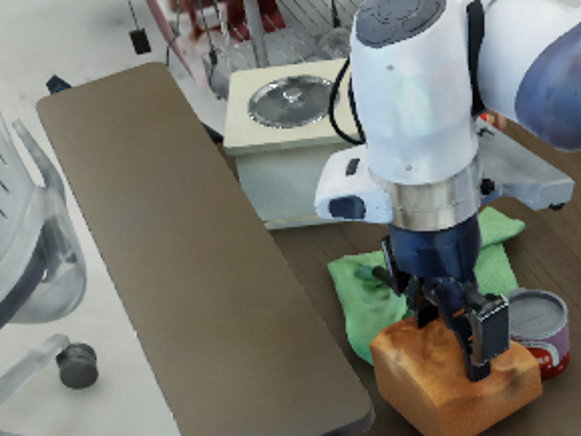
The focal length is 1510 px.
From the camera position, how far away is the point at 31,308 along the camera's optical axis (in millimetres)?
2056

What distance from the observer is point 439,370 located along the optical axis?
1.274m

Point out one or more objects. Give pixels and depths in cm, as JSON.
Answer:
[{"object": "orange block", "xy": [421, 360], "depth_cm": 128.1}, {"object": "steel pot lid", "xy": [298, 103], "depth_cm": 158.3}]

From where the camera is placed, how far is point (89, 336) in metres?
2.653

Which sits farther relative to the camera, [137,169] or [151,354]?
[137,169]

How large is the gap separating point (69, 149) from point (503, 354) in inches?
20.61

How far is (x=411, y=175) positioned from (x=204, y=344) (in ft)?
0.844

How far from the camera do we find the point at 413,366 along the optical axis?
1270 millimetres

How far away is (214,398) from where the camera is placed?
1225mm

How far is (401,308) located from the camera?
4.627 ft

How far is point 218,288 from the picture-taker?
52.65 inches

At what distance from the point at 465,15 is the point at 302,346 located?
1.030ft

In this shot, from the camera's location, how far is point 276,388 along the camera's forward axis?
1.221 m

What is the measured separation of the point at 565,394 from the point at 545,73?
0.373 metres

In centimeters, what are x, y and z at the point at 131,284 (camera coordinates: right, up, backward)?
(-14.2, -6.0, -136.4)

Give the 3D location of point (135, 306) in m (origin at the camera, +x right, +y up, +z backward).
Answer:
(-0.136, -0.078, -1.337)
